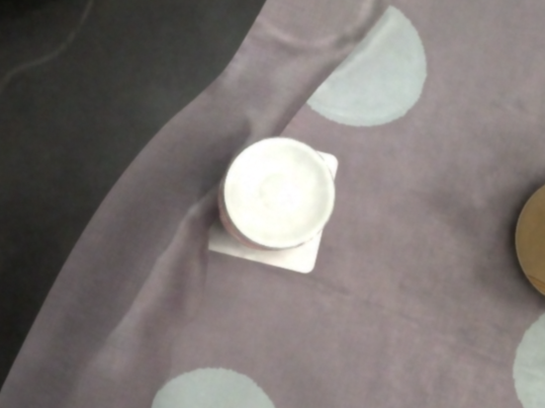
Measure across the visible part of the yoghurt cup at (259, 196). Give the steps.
Actual size ≈ 4.8 cm
Edges: (219, 186), (331, 214)
Size in pixels = sqrt((331 - 219)^2 + (214 - 186)^2) = 115 px
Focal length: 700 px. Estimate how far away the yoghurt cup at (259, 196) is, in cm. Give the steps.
Distance from the camera = focal length * actual size / size in pixels = 700 * 4.8 / 115 = 29.2 cm
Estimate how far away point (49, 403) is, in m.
0.336
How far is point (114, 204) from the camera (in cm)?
35.6
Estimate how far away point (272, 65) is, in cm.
36.0
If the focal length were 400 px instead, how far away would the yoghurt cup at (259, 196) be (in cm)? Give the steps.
Distance from the camera = focal length * actual size / size in pixels = 400 * 4.8 / 115 = 16.7 cm
